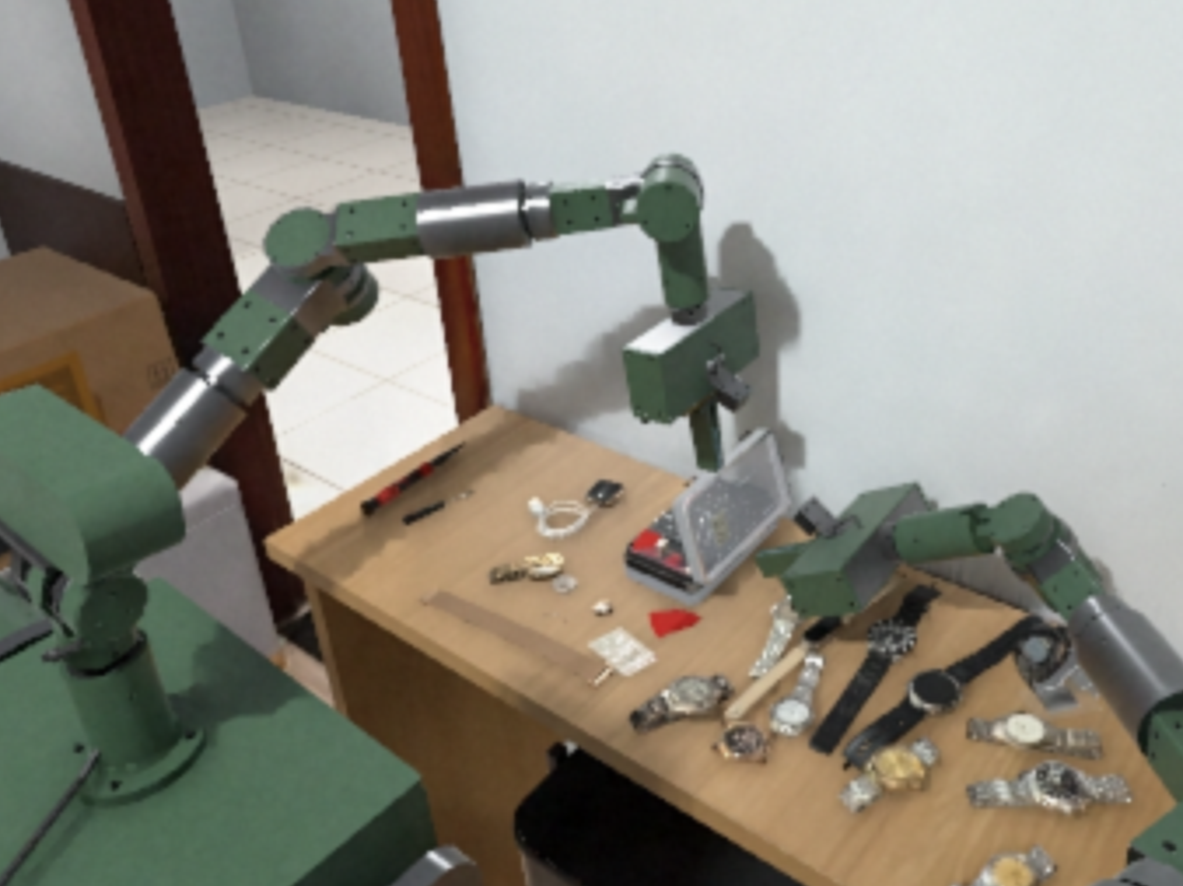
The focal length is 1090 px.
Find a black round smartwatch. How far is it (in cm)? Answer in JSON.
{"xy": [918, 705], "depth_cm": 93.8}
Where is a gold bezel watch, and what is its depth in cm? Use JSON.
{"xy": [880, 775], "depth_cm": 86.7}
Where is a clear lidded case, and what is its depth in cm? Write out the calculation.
Position in the image: (736, 499)
Edge pixels: (647, 588), (780, 455)
Apparent size = sqrt((780 - 647)**2 + (588 - 455)**2) = 188 px
Physical size ~ 19.0 cm
Depth = focal length * physical size / apparent size = 1090 * 19.0 / 188 = 110.2 cm
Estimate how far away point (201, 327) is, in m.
2.031
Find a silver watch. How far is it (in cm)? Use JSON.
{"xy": [1002, 870], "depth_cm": 79.1}
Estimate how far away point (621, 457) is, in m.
1.335
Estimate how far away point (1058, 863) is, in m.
0.807
